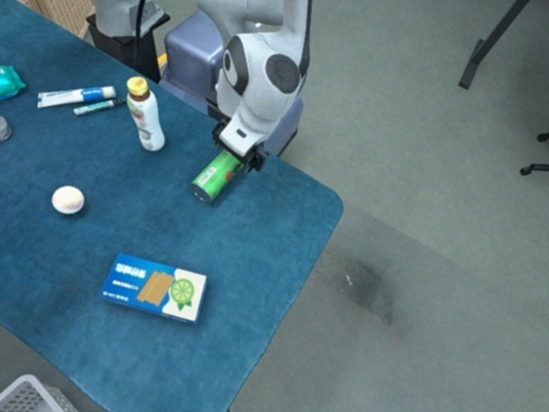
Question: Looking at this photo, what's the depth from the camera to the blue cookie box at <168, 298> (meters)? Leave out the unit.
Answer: 0.723

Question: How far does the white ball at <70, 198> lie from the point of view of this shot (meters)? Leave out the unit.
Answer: 0.785

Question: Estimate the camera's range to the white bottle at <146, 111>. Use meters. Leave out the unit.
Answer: 0.810

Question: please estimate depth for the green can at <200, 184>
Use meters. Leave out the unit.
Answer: 0.839

